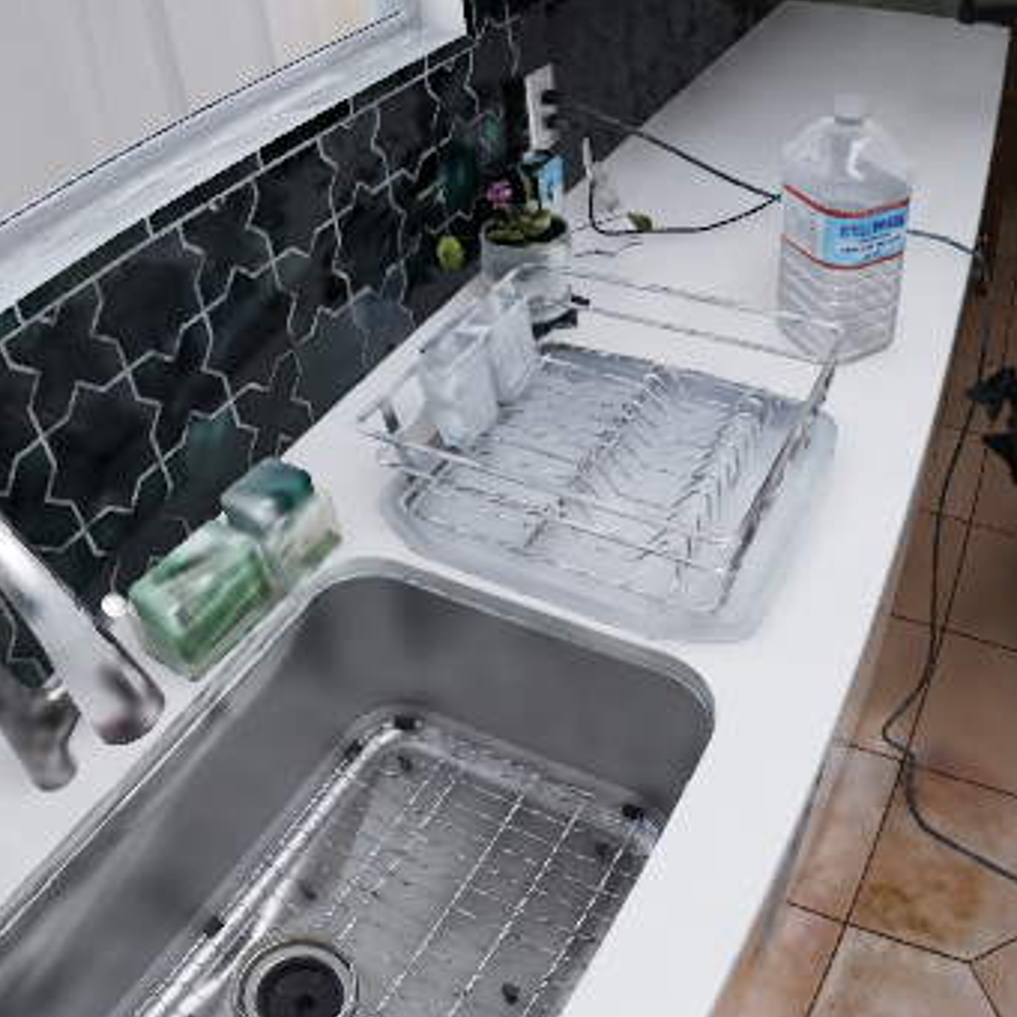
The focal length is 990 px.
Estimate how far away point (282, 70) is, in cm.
104.8
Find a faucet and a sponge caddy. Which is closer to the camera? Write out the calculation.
Faucet: pixel (55, 722), depth ≈ 75.0 cm
Sponge caddy: pixel (282, 575), depth ≈ 90.6 cm
Comparison: 75.0 < 90.6
Answer: faucet
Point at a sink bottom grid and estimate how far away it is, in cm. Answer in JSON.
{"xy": [509, 988], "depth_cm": 78.3}
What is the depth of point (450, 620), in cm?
94.1
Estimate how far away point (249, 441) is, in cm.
104.7
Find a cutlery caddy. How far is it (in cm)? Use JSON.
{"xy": [504, 366], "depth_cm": 102.0}
